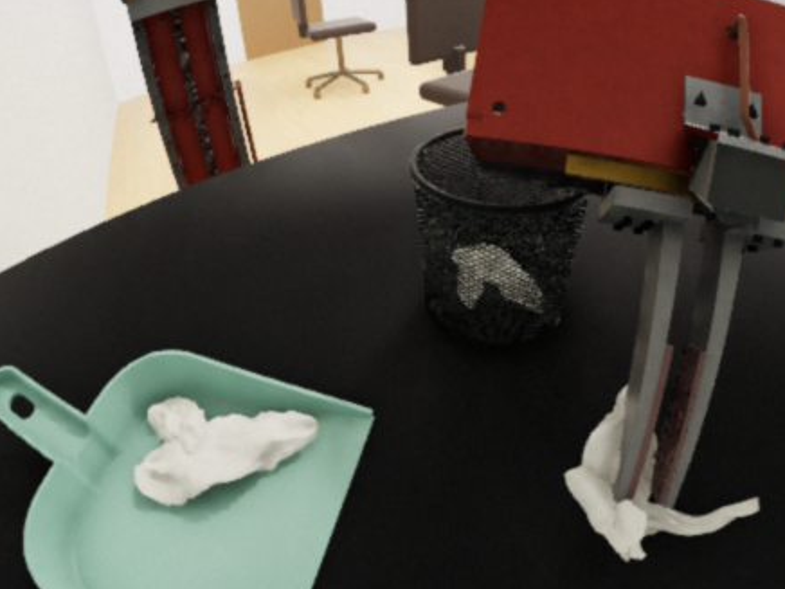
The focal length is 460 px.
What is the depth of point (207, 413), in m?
0.213
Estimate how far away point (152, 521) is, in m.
0.165
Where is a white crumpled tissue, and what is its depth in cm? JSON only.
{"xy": [602, 471], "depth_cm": 14.1}
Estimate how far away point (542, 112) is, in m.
0.131
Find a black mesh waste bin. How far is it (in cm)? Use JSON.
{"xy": [478, 335], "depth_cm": 24.0}
